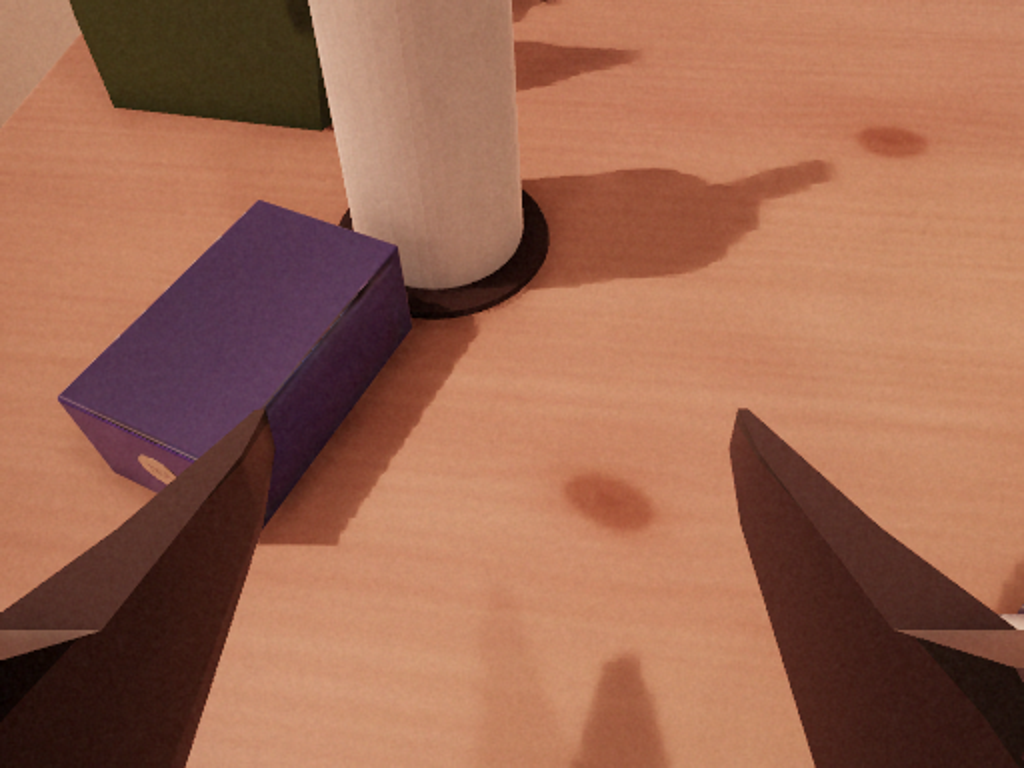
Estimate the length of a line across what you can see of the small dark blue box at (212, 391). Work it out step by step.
Physical size ≈ 11.1 cm
Opposite edges: (143, 485), (336, 226)
Size in pixels = √((336 - 143)² + (485 - 226)²) = 323 px
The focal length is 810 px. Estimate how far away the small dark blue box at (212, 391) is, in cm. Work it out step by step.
Distance from the camera = focal length · physical size / size in pixels = 810 · 11.1 / 323 = 27.8 cm
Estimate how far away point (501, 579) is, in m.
0.26
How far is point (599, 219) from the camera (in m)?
0.36
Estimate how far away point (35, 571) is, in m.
0.26
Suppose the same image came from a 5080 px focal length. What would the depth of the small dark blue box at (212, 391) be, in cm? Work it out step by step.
Distance from the camera = focal length · physical size / size in pixels = 5080 · 11.1 / 323 = 174.6 cm
